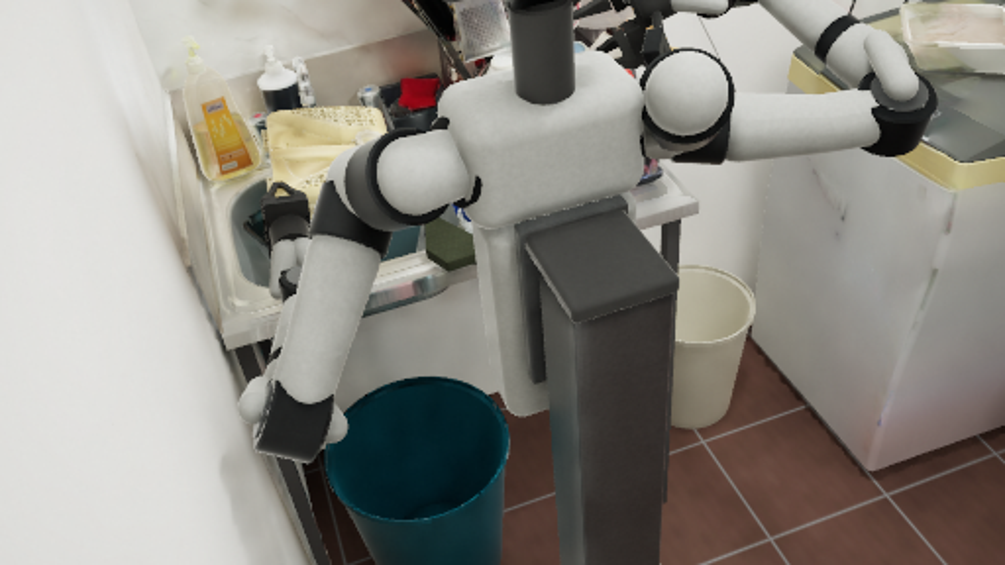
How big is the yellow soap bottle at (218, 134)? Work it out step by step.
Real size ≈ 20.2 cm
Edge pixels: (188, 74), (239, 176)
Size in the image = √((239 - 188)² + (176 - 74)²) = 114 px
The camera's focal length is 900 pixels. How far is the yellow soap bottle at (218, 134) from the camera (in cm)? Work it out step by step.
Distance = focal length · real size / size in the image = 900 · 20.2 / 114 = 159.5 cm
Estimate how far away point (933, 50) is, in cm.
167.4
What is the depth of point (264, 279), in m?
1.648
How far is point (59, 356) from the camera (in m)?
0.556
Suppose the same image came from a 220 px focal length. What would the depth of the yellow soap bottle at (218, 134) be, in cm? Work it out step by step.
Distance = focal length · real size / size in the image = 220 · 20.2 / 114 = 39.0 cm
